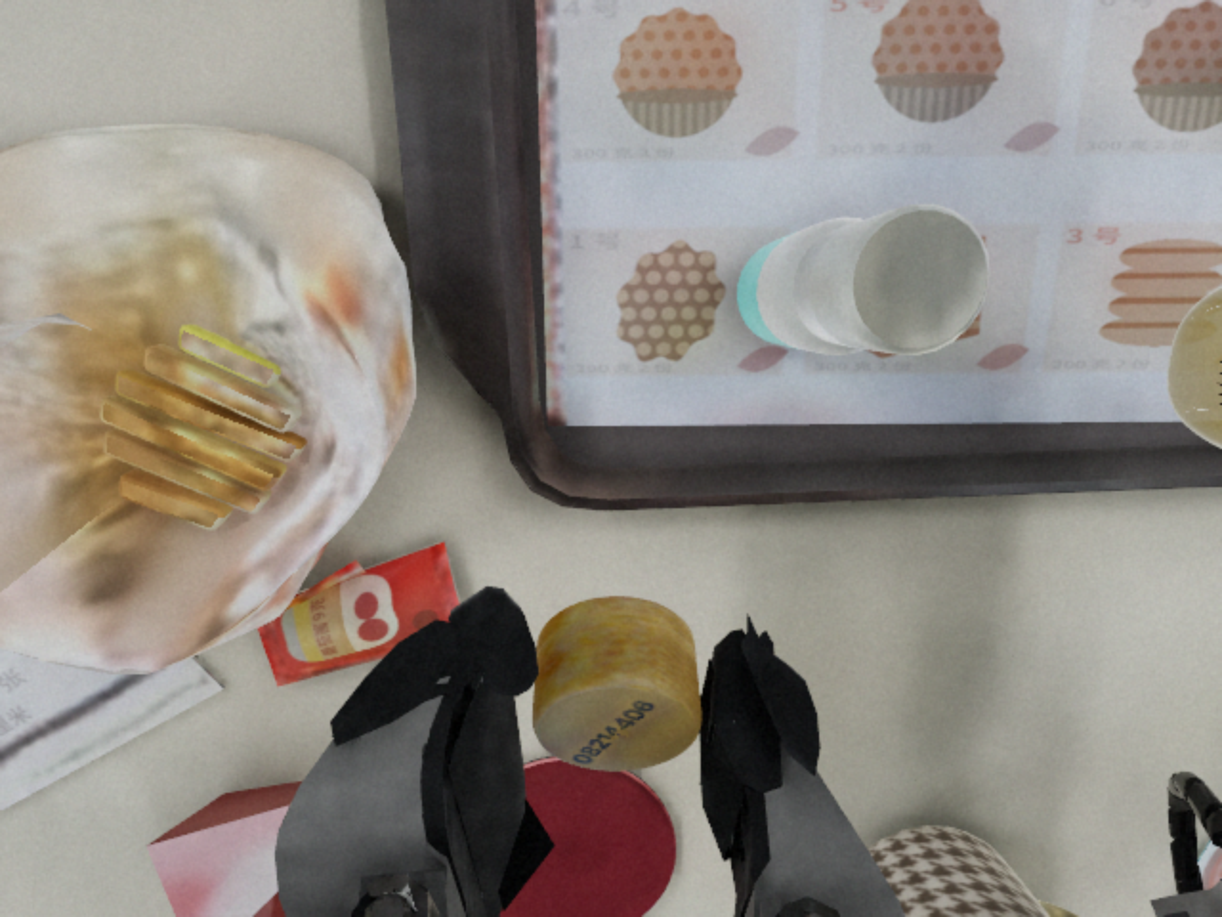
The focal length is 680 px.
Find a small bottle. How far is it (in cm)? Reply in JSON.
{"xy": [789, 314], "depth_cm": 18.4}
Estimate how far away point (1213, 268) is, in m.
0.240
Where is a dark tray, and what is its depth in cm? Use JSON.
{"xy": [474, 69], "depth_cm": 21.3}
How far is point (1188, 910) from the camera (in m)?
0.174
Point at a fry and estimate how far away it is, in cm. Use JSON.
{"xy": [237, 455], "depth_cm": 22.6}
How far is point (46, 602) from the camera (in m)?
0.209
